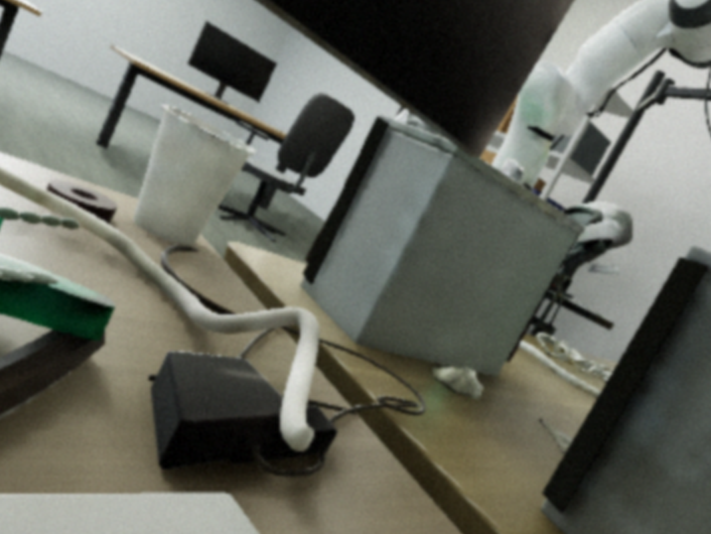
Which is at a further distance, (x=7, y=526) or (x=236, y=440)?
(x=236, y=440)

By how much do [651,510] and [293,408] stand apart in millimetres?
222

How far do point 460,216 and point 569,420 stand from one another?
0.292 metres

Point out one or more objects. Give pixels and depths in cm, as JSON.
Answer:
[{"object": "grey case", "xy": [436, 236], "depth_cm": 51.9}, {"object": "white rope", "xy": [291, 426], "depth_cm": 26.6}, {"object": "black block", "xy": [242, 418], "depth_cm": 26.7}, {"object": "white cup", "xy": [194, 174], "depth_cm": 55.0}]

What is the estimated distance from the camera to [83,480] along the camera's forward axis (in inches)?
8.93

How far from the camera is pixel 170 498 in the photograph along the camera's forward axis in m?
0.166

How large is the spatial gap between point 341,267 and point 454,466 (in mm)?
258

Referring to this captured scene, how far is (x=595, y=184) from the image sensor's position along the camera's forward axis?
1647 millimetres

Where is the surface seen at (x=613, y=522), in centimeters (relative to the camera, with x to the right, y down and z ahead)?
(16.1, 16.0, 32.4)

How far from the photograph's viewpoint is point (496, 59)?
0.314 metres

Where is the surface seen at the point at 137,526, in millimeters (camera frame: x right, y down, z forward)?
(-55, 67, 151)

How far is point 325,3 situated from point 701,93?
138.7 centimetres

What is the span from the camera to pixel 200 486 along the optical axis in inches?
9.85

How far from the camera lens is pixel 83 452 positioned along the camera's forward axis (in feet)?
0.794

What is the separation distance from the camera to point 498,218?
0.548 metres

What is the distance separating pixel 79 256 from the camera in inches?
17.16

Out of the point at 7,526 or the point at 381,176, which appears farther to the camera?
the point at 381,176

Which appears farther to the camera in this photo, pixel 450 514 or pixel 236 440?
pixel 450 514
